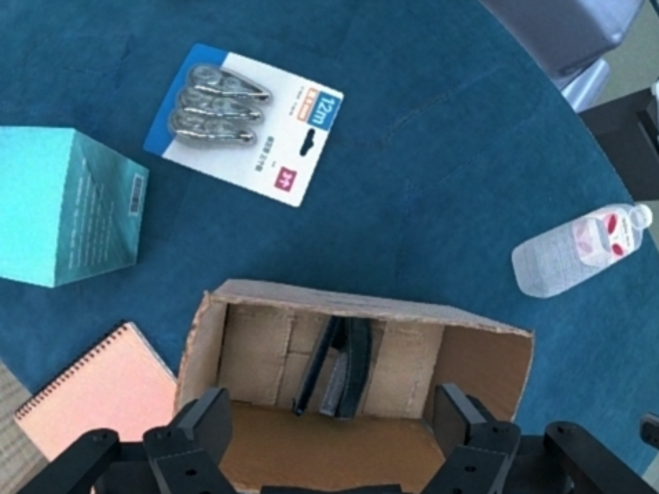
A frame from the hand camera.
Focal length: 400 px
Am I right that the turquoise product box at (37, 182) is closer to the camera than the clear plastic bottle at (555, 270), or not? yes
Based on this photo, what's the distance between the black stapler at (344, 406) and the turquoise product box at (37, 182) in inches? Around 12in.
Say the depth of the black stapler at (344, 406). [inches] The black stapler at (344, 406) sits about 14in away.
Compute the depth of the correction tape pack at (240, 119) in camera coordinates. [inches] It's about 14in away.
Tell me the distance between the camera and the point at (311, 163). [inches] That's 15in.
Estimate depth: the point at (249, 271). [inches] The camera is 14in from the point at (249, 271).
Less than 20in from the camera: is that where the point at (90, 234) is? yes
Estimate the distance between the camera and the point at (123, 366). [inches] I'd estimate 13in.
